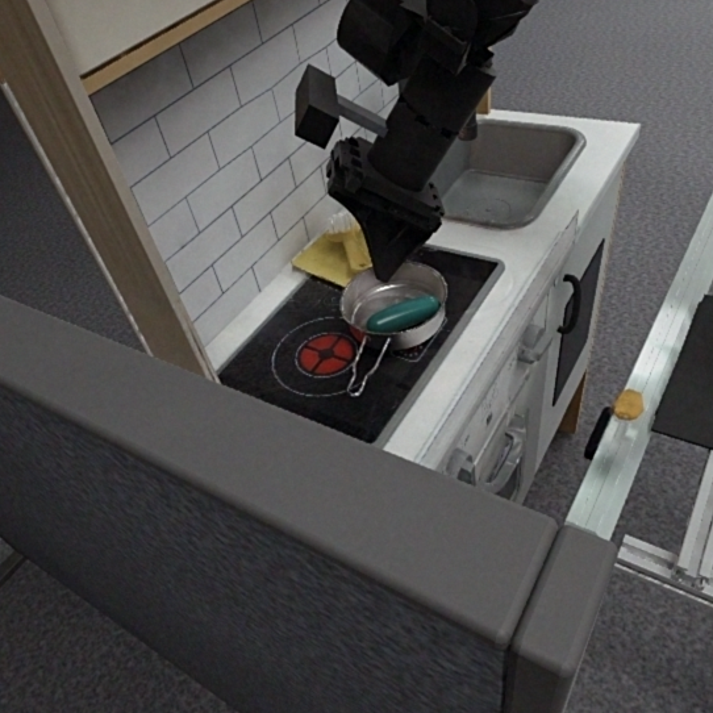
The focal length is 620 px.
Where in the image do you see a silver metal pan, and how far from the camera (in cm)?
(416, 280), 60.4 cm

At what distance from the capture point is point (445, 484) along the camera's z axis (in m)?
0.206

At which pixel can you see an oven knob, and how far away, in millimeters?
(532, 346), 637 millimeters

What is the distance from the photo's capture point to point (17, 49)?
367mm

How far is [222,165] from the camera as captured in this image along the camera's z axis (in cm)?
58.6

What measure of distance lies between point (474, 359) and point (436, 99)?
22.4cm

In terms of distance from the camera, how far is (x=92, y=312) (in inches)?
71.02

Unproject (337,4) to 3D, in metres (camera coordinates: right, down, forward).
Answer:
(-0.021, -0.372, 0.666)

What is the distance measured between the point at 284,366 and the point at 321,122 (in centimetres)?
22.9

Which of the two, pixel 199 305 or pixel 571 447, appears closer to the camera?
pixel 199 305

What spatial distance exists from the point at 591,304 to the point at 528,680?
84.1cm

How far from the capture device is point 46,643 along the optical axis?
1.096 meters

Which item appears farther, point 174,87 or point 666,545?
point 666,545

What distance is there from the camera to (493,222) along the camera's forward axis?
0.706 metres

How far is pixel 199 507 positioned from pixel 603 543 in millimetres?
152

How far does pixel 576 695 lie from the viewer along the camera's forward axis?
0.925 m

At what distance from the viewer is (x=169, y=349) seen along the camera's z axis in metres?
0.542

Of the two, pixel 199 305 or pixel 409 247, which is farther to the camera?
pixel 199 305

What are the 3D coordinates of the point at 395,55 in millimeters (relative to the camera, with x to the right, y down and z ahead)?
(29, -230, 482)
